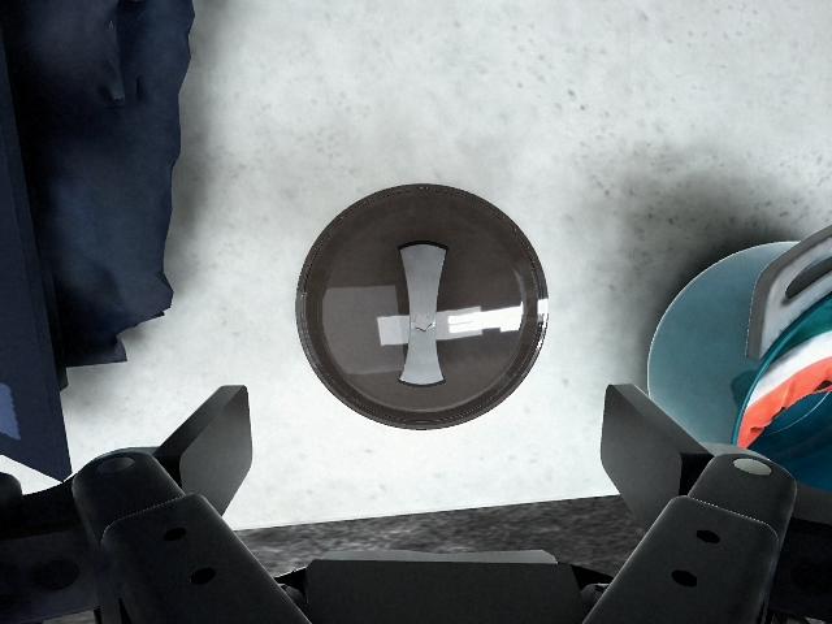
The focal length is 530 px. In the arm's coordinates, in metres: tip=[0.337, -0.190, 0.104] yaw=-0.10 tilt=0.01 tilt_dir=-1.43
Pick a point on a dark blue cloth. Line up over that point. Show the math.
Dark blue cloth: pixel (76, 72)
Where the gripper would land: (422, 319)
Error right in the picture ≈ -0.113 m
Error up in the picture ≈ 0.092 m
Picture right, in the arm's axes = (cos(yaw), sin(yaw)) = (cos(-0.10), sin(-0.10)) = (0.995, -0.100)
Picture up, in the arm's axes = (-sin(yaw), cos(yaw)) = (0.100, 0.995)
Move = error right · picture right + error up · picture up = -0.113 · (0.995, -0.100) + 0.092 · (0.100, 0.995) = (-0.103, 0.103) m
Goal = tip + move = (0.337, -0.190) + (-0.103, 0.103) = (0.234, -0.087) m
Length of the move = √((-0.103)² + 0.103²) = 0.146 m
Lined up to begin with (within 0.02 m)? 0.146 ≥ 0.02, so no
